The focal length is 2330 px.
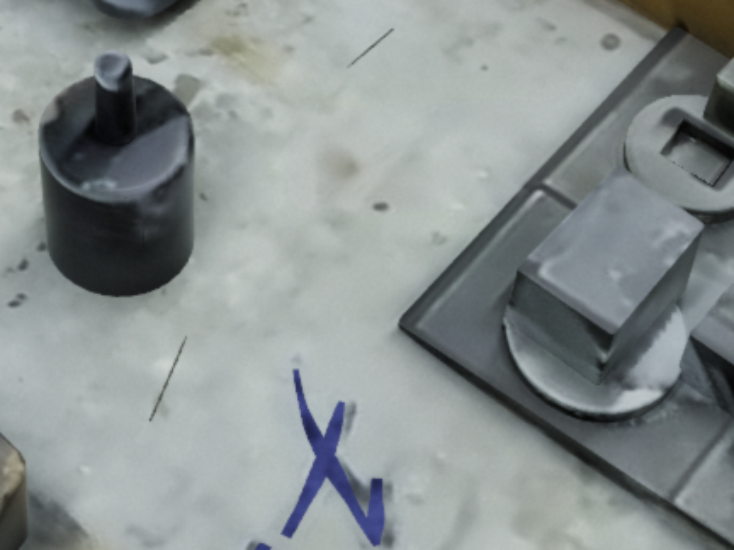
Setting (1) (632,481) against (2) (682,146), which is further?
(2) (682,146)

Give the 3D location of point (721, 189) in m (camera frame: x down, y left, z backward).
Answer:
(-0.020, -0.083, -0.546)

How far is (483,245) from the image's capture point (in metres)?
0.539

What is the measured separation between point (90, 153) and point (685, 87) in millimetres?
154

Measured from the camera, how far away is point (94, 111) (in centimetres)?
50.8

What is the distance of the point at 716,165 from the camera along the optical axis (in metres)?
0.556

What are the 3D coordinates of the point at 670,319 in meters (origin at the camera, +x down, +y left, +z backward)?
(0.010, -0.068, -0.525)

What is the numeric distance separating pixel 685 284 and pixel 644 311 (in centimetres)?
2.3

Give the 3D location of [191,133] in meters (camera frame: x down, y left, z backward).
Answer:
(-0.031, 0.038, -0.507)

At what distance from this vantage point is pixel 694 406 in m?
0.520

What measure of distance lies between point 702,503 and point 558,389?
0.130 ft

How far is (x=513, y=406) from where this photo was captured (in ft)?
1.704

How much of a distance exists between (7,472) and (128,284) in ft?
0.227

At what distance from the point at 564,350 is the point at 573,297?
0.017 m

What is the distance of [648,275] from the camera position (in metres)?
0.506

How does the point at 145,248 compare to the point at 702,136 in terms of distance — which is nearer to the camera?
the point at 145,248

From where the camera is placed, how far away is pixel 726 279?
0.539 m

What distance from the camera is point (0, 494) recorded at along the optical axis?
0.465 metres

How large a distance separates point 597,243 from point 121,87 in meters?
0.109

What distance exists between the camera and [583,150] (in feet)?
1.824

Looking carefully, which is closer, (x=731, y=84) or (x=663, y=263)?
(x=663, y=263)
